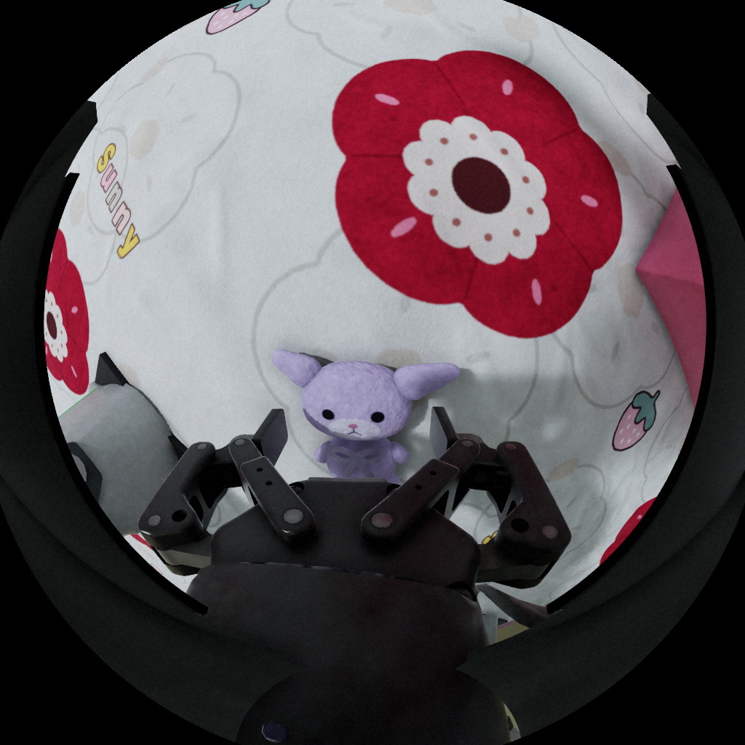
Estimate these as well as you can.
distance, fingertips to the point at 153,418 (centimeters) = 20.1
